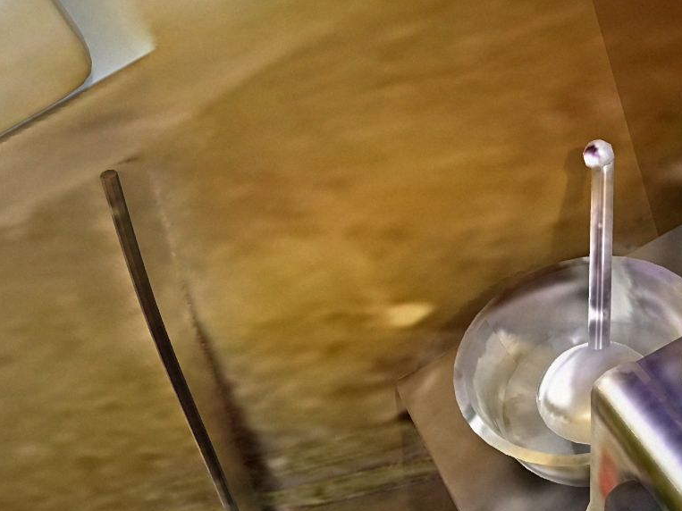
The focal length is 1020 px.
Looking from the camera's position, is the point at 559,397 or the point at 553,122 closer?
the point at 559,397

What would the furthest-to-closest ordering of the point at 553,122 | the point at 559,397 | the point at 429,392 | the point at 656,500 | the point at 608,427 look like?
the point at 429,392, the point at 553,122, the point at 559,397, the point at 608,427, the point at 656,500

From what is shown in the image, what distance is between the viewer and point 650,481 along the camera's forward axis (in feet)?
1.253

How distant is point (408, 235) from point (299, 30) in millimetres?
135

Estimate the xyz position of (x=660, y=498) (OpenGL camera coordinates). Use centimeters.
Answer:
(11.8, -9.0, -37.8)

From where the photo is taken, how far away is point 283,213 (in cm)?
51.3

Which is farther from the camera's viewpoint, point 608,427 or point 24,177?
point 24,177

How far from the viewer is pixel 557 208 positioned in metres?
0.565

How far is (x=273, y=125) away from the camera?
483mm

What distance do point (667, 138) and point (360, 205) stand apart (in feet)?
0.579

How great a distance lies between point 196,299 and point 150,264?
34mm

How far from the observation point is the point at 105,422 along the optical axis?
55.6cm

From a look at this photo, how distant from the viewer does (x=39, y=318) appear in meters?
0.506

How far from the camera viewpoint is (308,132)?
19.32 inches

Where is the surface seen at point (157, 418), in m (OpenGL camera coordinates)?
(-0.102, -0.090, -0.566)

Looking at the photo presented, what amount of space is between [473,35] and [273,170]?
116 millimetres

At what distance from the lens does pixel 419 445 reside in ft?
2.110

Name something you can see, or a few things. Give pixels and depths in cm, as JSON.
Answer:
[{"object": "steel ladle", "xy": [568, 381], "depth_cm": 50.0}]
